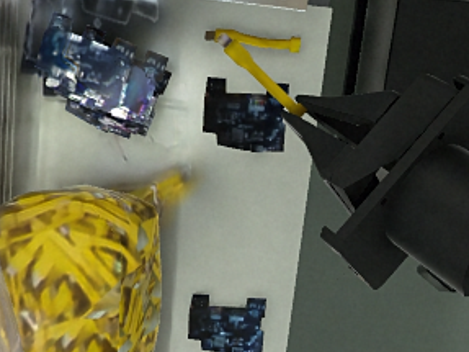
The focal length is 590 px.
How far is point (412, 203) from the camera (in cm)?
26.8
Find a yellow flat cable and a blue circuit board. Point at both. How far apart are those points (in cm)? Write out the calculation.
Yellow flat cable: pixel (237, 56), depth ≈ 33.6 cm
Blue circuit board: pixel (95, 69), depth ≈ 40.1 cm
Gap across the image ≈ 9.7 cm
Depth gap = 40.1 - 33.6 = 6.5 cm
Distance = √(gap across the image² + depth gap²) = √(9.7² + 6.5²) = 11.7 cm
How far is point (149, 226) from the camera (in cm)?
42.3
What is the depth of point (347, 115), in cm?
30.6
